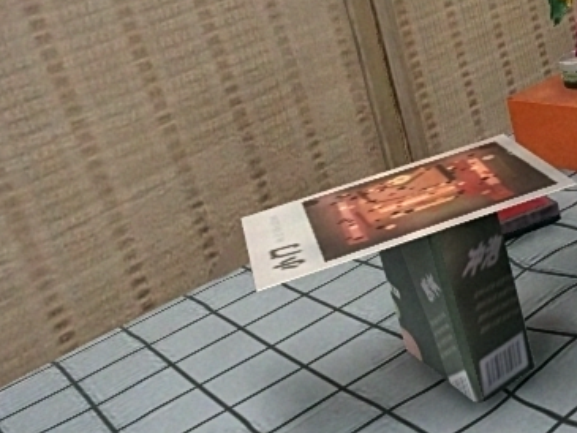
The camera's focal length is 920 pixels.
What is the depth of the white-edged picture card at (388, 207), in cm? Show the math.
Real size ≈ 13.8 cm
Edge pixels: (249, 254), (538, 157)
Size in the image = √((538 − 249)² + (254 − 157)²) = 305 px
Distance from the camera = focal length × real size / size in the image = 920 × 13.8 / 305 = 41.6 cm
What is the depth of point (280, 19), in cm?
74.1
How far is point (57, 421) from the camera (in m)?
0.490
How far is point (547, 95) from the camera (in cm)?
64.7
